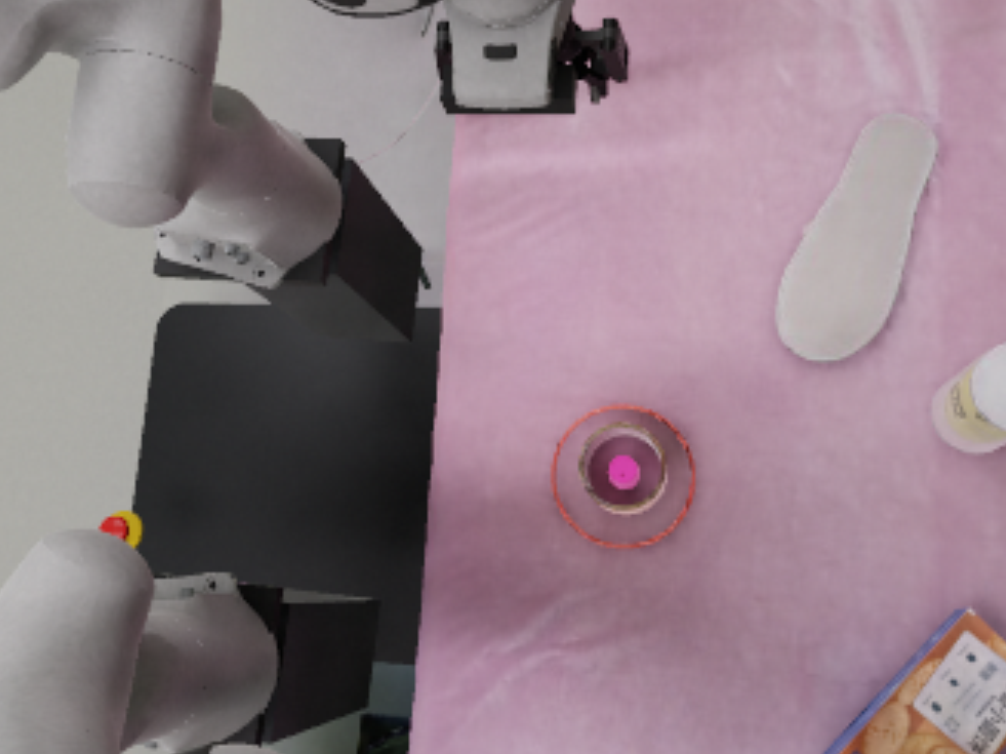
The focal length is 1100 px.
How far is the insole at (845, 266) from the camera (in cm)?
119.0
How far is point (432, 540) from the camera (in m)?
1.14
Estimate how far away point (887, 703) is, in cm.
98.2
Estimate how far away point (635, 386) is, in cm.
114.1
